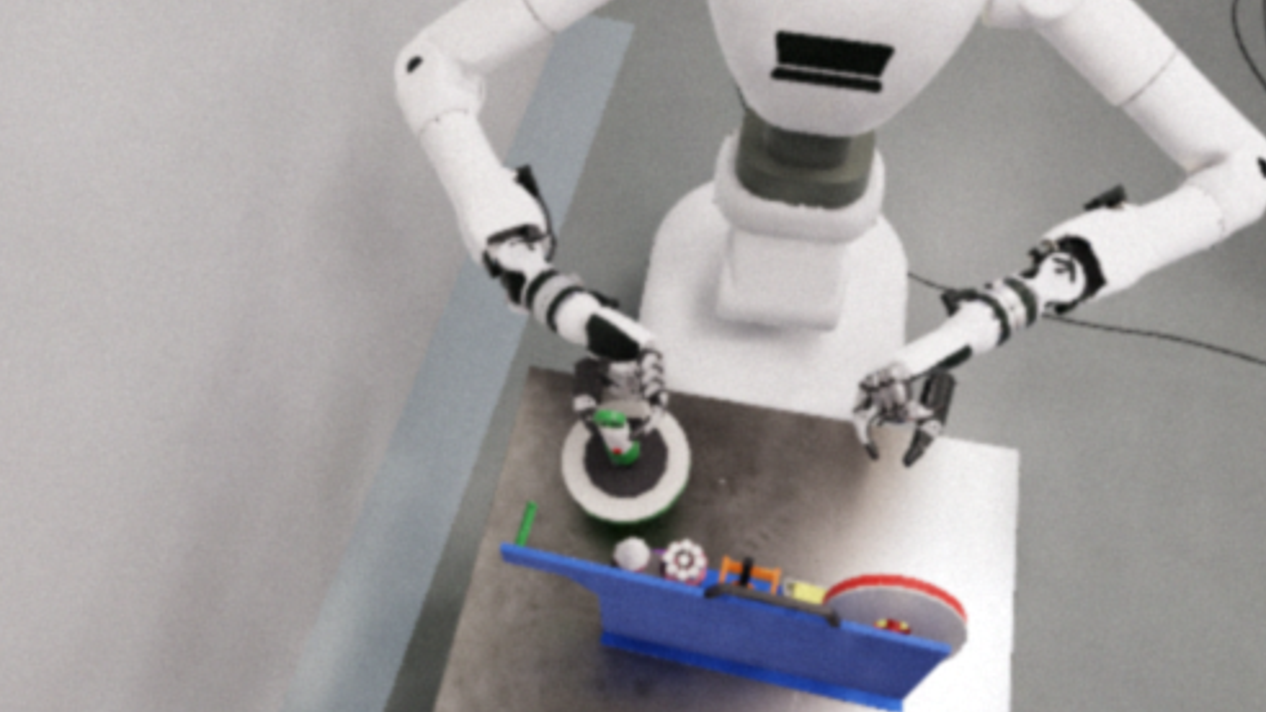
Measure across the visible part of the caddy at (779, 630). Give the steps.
Physical size ≈ 42.4 cm
Opposite edges: (503, 555), (933, 672)
Size in the image = √((933 - 503)² + (672 - 555)²) = 446 px
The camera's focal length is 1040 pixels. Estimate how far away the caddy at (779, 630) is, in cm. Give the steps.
Depth = focal length × physical size / size in the image = 1040 × 42.4 / 446 = 98.9 cm
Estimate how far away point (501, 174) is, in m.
1.186
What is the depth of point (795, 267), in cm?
160.5
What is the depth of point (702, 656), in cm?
111.9
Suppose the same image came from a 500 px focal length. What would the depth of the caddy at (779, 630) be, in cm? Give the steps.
Depth = focal length × physical size / size in the image = 500 × 42.4 / 446 = 47.5 cm
